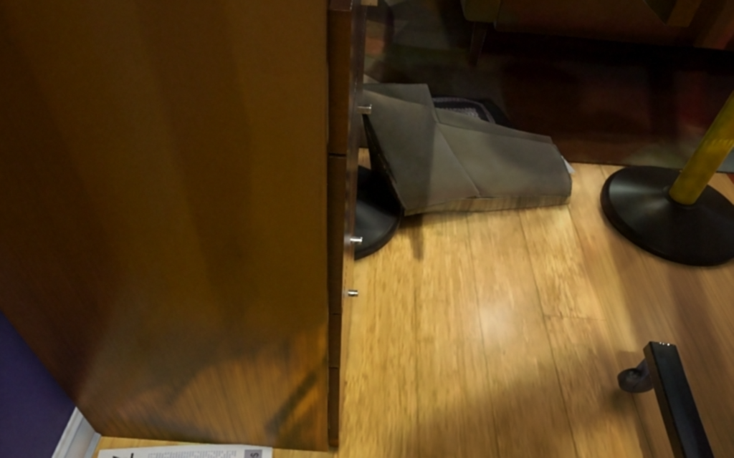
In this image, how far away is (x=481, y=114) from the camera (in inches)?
59.68

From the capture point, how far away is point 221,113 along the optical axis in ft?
1.284

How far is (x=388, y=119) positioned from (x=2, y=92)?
36.02 inches

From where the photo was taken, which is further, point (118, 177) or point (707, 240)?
point (707, 240)

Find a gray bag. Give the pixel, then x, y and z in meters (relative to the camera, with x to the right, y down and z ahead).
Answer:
[471, 154], at (0.271, -0.193, 1.316)

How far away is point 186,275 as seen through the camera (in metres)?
0.536

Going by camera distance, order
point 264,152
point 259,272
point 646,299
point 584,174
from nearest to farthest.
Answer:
point 264,152 < point 259,272 < point 646,299 < point 584,174

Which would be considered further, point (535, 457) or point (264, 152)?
point (535, 457)

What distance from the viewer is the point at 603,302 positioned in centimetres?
111.8

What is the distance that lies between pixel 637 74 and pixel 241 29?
1914mm

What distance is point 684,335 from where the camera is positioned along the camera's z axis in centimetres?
106.7

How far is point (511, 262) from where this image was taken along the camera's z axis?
118.4cm

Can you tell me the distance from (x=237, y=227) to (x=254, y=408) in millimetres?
384

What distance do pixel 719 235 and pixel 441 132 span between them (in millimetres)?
721

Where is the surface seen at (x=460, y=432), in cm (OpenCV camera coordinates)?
(16.5, 36.0, 89.5)

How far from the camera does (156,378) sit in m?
0.701

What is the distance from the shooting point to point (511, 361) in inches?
39.38

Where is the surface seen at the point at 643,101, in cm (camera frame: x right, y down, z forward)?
(94.1, -43.6, 172.7)

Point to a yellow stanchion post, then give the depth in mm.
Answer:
(671, 232), 1233 mm
